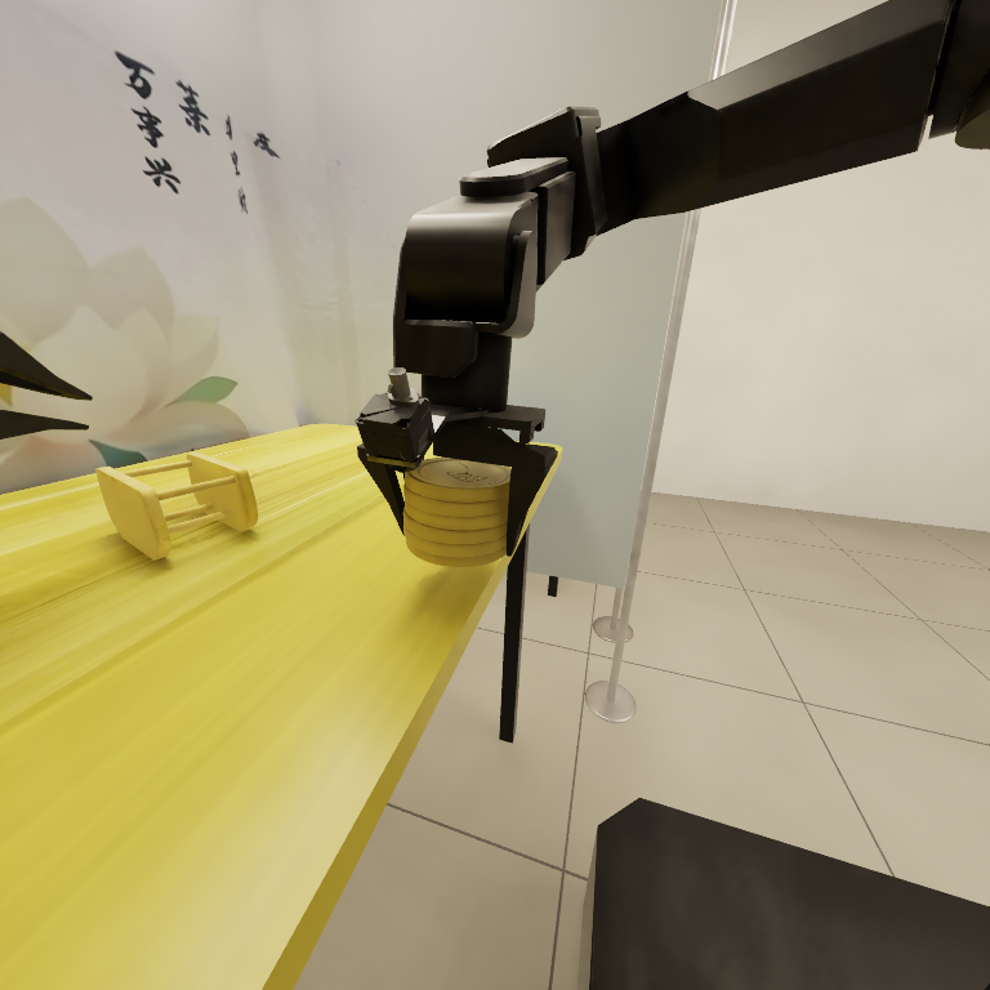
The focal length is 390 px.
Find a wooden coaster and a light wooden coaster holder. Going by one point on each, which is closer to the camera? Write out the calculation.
Wooden coaster: pixel (424, 543), depth: about 25.9 cm
Light wooden coaster holder: pixel (126, 505), depth: about 32.4 cm
Compare the depths: 25.9 < 32.4
Closer to the camera: wooden coaster
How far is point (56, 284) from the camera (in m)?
0.482
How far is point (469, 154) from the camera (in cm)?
70.5
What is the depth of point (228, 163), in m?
0.668
